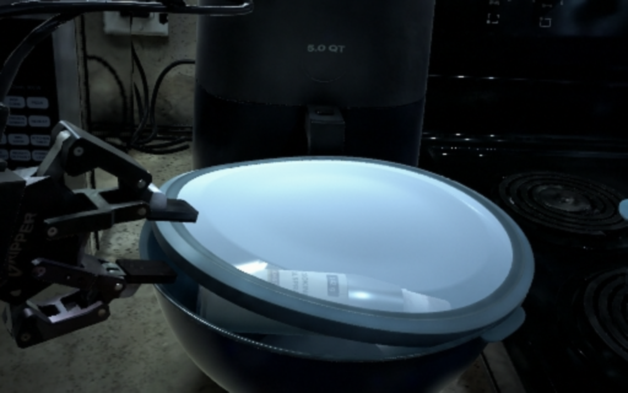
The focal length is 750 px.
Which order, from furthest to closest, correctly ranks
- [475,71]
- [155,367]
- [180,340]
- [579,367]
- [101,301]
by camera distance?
[475,71] → [155,367] → [579,367] → [180,340] → [101,301]

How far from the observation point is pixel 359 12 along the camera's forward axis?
0.733 meters

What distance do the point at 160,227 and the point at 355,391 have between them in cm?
17.5

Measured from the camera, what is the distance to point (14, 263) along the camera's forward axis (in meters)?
0.418

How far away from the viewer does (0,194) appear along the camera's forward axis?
303 mm

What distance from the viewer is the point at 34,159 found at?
65.9 cm

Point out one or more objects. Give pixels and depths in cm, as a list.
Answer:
- lid (395, 279): 50.5 cm

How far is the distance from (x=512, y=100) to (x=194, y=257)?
1.952ft

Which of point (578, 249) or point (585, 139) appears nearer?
point (578, 249)

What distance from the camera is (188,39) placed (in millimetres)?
1017

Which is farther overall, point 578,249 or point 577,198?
point 577,198

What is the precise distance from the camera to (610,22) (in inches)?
35.68

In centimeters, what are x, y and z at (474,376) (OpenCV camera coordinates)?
(13.9, 15.6, 64.9)

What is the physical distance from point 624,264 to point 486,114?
0.304m

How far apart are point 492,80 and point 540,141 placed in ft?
0.355

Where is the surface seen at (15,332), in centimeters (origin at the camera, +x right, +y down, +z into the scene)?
(-17.7, 8.0, 44.2)

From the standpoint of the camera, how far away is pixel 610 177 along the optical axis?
92.3 cm

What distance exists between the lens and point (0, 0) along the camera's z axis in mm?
601
